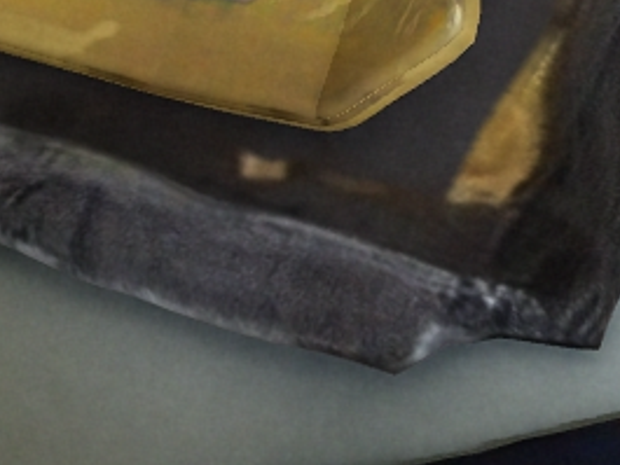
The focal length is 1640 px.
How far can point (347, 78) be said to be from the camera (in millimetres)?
583

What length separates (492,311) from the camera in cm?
57.0

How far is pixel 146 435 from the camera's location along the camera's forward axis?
22.61 inches

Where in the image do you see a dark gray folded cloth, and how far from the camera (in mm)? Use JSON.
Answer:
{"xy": [230, 241], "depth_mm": 583}

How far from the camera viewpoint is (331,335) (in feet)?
1.849

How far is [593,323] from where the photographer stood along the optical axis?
567 mm

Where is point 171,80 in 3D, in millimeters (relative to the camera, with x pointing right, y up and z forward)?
(-50, 56, 612)

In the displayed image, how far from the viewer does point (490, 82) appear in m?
0.618

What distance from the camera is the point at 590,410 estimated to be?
0.564m

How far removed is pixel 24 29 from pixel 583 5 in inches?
8.40

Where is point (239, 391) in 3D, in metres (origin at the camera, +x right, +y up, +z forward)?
(-0.024, -0.055, 0.579)

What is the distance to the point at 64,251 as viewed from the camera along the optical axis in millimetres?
588
